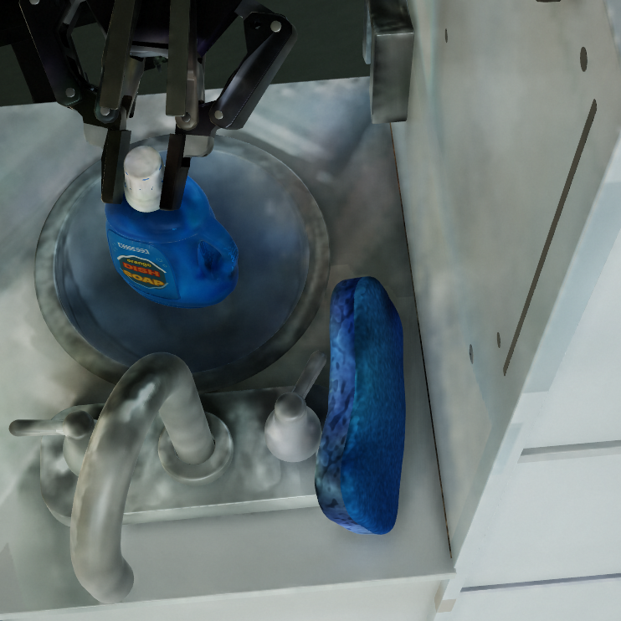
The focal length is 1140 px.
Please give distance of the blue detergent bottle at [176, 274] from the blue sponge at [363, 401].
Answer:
approximately 15.1 cm
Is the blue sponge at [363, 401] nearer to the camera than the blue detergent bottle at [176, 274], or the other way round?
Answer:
the blue sponge
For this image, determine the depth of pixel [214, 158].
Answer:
approximately 67.2 cm
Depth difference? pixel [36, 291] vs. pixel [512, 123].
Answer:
approximately 29.9 cm
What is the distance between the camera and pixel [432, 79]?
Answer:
approximately 48.5 cm
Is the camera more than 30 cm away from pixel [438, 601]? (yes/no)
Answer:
yes
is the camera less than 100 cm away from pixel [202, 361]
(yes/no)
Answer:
yes
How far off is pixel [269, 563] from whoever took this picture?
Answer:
approximately 56.2 cm
